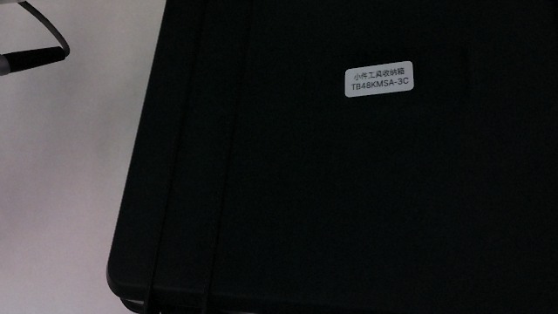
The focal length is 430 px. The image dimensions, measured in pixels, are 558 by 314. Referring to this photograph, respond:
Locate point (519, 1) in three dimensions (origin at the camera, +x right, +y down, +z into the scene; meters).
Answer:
(0.101, -0.065, 0.182)

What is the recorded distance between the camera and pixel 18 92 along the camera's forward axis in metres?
0.484

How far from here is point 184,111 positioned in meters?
0.223

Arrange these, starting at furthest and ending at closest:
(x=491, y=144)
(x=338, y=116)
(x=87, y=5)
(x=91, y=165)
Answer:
(x=87, y=5), (x=91, y=165), (x=338, y=116), (x=491, y=144)

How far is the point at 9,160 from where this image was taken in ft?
1.482

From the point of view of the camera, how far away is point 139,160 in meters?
0.223

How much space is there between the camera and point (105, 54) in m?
0.456

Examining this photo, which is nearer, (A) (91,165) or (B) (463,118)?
(B) (463,118)

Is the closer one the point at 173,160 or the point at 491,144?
the point at 491,144

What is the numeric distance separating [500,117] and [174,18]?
0.180m

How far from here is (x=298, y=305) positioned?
0.172 m

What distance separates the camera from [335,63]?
0.670 feet

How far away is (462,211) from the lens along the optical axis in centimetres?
16.2

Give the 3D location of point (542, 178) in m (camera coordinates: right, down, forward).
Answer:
(0.095, 0.008, 0.156)

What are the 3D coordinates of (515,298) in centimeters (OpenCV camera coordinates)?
(8.0, 4.8, 14.7)

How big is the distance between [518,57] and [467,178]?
0.180 feet

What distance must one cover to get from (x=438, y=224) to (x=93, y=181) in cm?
33.2

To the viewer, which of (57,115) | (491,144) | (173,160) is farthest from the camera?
(57,115)

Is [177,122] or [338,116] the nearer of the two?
[338,116]

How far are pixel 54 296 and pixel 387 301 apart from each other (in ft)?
1.056

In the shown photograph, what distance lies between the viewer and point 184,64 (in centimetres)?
23.6

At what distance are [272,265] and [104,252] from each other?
0.243 m

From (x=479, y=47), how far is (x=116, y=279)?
19.2cm
